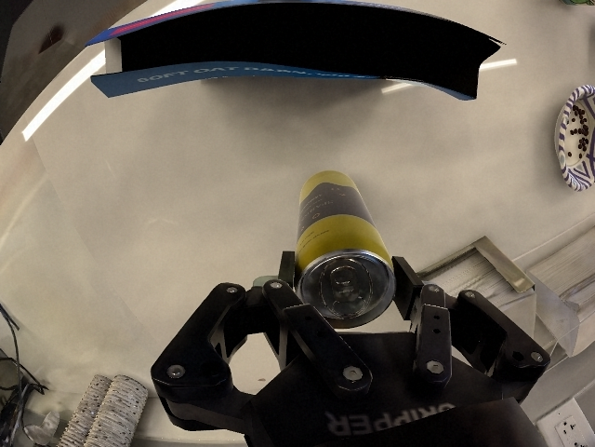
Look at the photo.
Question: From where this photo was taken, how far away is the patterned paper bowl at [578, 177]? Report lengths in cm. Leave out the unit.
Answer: 25.3

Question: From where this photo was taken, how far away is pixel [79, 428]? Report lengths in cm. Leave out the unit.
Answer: 33.4

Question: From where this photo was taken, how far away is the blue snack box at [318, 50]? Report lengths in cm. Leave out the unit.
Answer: 23.0

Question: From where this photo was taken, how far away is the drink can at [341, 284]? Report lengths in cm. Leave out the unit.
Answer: 13.9

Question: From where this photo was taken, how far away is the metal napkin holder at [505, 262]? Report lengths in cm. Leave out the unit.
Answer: 26.2

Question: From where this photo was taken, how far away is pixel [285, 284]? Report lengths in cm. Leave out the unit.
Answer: 11.8

